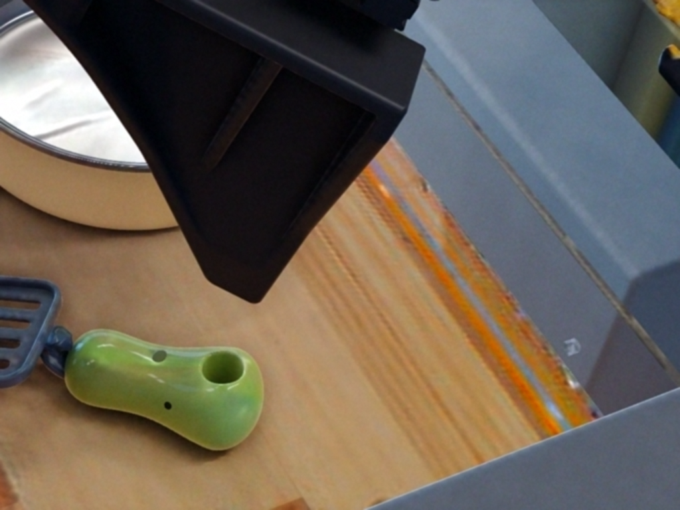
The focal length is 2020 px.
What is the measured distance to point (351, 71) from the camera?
34.9cm

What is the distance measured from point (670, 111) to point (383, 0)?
0.291 meters

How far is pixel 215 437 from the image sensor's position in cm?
46.3

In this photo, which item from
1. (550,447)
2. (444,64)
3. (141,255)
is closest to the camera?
(550,447)

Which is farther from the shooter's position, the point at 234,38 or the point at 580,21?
the point at 580,21

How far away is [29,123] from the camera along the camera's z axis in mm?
531

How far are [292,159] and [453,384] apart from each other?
0.428 feet

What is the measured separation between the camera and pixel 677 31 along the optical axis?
608 mm

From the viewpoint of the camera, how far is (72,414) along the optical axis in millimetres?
474

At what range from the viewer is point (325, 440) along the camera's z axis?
481mm

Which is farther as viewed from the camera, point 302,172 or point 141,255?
point 141,255

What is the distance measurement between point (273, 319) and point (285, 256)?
0.340ft

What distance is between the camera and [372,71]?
352mm

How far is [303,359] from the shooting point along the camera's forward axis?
49.6cm

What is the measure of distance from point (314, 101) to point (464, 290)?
0.156 metres

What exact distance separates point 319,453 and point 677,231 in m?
0.402

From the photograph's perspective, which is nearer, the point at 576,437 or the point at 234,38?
the point at 576,437

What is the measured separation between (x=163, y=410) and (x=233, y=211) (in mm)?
83

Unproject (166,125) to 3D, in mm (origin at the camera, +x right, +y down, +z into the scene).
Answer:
(-33, -25, 386)

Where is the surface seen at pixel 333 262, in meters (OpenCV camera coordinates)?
(-0.002, 0.002, 0.519)

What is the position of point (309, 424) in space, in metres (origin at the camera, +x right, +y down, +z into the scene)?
(-0.007, 0.041, 0.484)

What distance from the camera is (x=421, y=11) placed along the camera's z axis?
0.913m

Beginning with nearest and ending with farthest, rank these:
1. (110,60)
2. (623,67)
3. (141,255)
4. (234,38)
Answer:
(234,38)
(110,60)
(141,255)
(623,67)
